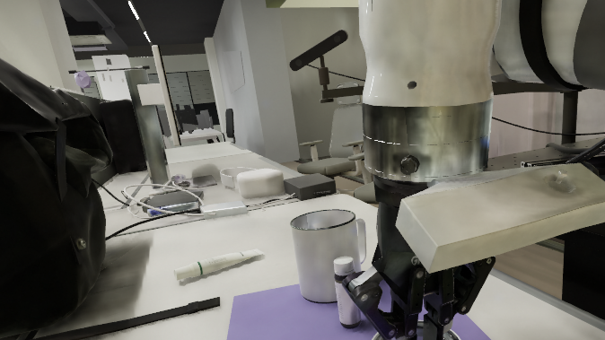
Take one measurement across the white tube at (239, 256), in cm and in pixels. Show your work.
Actual size ≈ 10.5 cm
Edge pixels: (200, 268), (261, 251)
Apparent size = √((261 - 200)² + (268 - 251)²) = 63 px
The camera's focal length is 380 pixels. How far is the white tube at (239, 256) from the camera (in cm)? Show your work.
Distance = focal length × actual size / apparent size = 380 × 10.5 / 63 = 63.3 cm
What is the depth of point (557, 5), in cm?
21.5
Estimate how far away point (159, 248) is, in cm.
77.5
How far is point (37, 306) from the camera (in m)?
0.481
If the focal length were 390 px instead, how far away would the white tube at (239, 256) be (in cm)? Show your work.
Distance = focal length × actual size / apparent size = 390 × 10.5 / 63 = 65.0 cm
